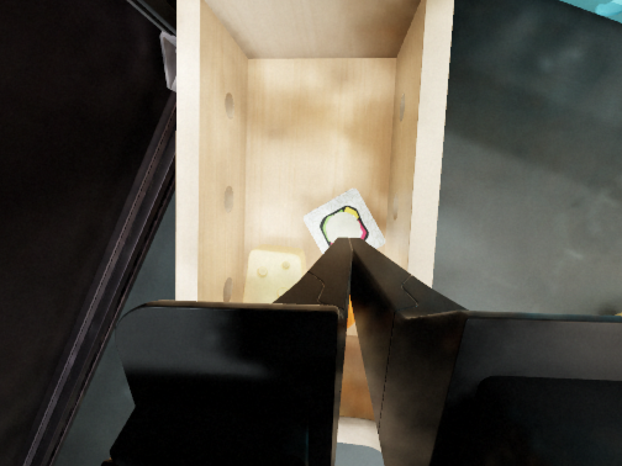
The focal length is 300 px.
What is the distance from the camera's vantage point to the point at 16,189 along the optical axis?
0.139m

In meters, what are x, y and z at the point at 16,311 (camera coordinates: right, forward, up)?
(-0.170, 0.177, -0.044)

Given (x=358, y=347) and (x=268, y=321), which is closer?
(x=268, y=321)

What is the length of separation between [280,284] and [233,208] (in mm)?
54

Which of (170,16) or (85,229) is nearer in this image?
(170,16)

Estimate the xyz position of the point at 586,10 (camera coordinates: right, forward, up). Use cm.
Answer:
(16.8, 17.7, 13.6)

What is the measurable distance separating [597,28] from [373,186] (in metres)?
0.165

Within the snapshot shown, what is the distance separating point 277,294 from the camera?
191mm

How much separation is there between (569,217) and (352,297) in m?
0.185

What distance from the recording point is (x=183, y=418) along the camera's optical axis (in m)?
0.041

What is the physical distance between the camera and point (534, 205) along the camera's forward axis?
0.649ft

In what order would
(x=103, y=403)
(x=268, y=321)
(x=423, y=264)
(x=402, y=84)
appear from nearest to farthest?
1. (x=268, y=321)
2. (x=423, y=264)
3. (x=402, y=84)
4. (x=103, y=403)

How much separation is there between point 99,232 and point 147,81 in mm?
111

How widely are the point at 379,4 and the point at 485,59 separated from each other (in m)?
0.102

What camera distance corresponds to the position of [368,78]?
18.3 cm

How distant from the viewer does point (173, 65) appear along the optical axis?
0.179m

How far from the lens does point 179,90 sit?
12.9cm

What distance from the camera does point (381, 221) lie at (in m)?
0.196

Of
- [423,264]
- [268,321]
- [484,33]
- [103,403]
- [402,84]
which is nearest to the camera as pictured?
[268,321]

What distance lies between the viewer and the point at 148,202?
205 millimetres

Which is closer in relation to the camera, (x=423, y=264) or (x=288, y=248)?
(x=423, y=264)

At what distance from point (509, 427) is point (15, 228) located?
204 mm

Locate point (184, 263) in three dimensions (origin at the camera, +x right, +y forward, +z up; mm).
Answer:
(-58, 141, -13)
